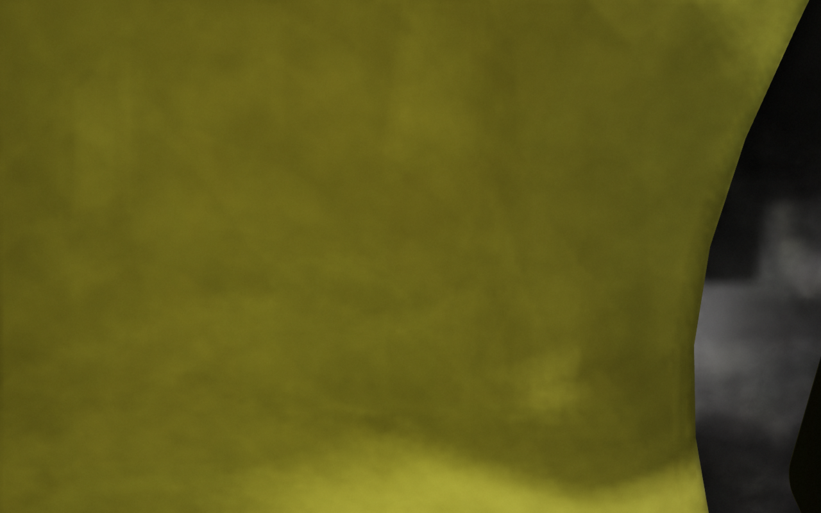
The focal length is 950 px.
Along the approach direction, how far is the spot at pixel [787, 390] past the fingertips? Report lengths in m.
0.008 metres from the fingertips.
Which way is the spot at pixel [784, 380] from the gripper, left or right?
Pretty sure it's right.
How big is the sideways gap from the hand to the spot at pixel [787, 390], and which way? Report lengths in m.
Should be 0.052 metres right.
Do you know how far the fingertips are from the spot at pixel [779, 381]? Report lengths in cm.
The fingertips are 5.4 centimetres from the spot at pixel [779, 381].
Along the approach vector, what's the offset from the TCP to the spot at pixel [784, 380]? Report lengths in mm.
9 millimetres from the fingertips.
